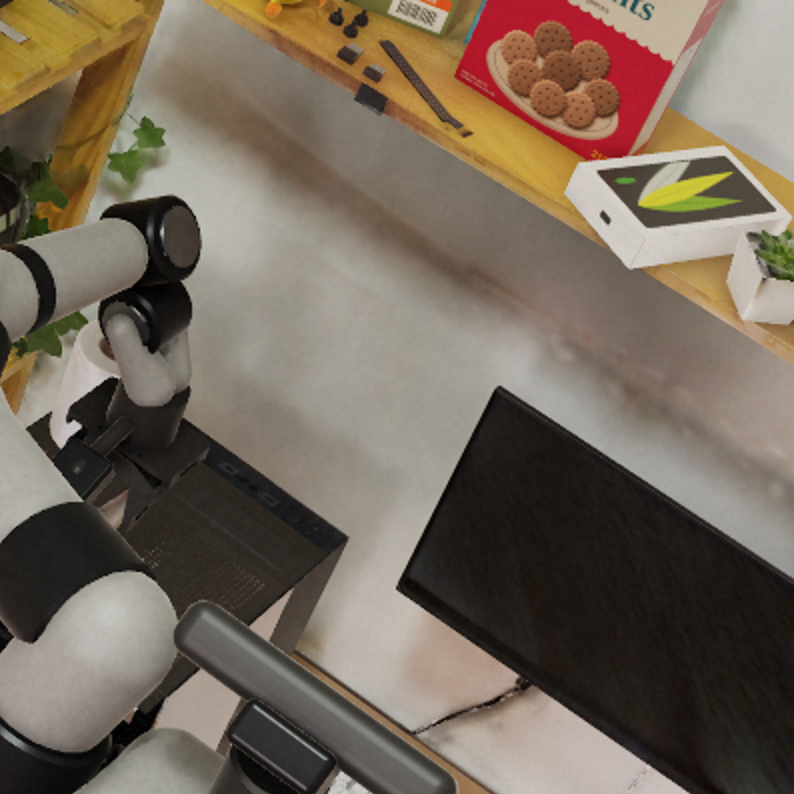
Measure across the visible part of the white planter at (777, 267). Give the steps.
True size ≈ 6.4 cm
Edge pixels: (777, 236), (777, 323)
Size in the image = 323 - 236 = 87 px
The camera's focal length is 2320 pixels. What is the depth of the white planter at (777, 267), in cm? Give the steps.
Distance from the camera = focal length · true size / size in the image = 2320 · 6.4 / 87 = 170.7 cm
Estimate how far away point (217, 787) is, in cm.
130.1
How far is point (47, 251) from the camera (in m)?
1.621
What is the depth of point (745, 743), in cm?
192.1
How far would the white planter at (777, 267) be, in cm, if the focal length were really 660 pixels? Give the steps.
Distance from the camera = focal length · true size / size in the image = 660 · 6.4 / 87 = 48.6 cm
